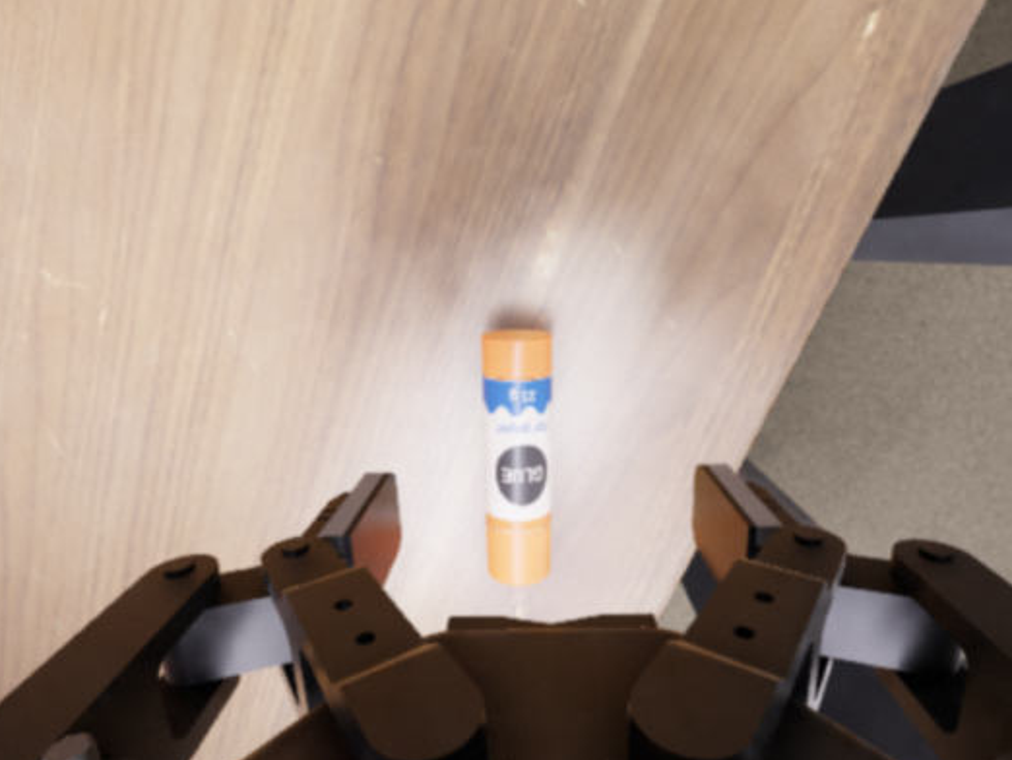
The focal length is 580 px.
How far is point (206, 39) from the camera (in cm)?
21.4
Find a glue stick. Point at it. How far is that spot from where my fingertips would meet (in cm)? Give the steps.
Where the fingertips would meet: pixel (545, 501), depth ≈ 15.4 cm
Glue stick: pixel (505, 400), depth ≈ 22.2 cm
Ahead = object depth - fingertip depth = 22.2 - 15.4 = 6.8 cm
Right of the fingertips ≈ -1.2 cm
Down from the fingertips ≈ -2.7 cm
Straight-line distance = √(ahead² + right² + down²) = √(6.8² + (-1.2)² + (-2.7)²) = 7.4 cm
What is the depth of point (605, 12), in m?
0.211
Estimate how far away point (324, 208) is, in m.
0.230
